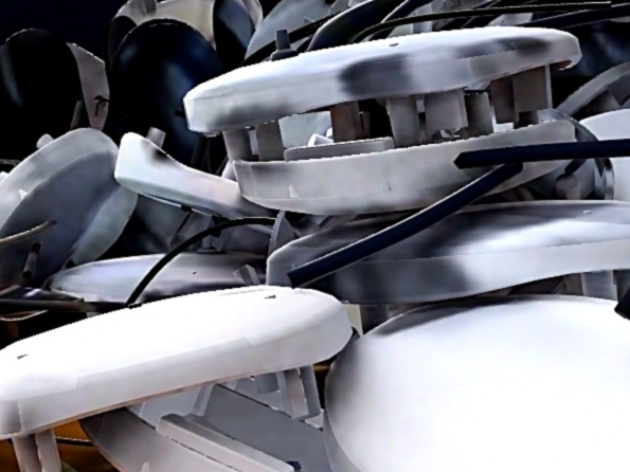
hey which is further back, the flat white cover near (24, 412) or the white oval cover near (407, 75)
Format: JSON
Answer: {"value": "white oval cover"}
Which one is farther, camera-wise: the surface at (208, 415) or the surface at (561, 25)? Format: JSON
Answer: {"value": "surface at (561, 25)"}
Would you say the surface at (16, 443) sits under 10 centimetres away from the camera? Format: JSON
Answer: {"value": false}
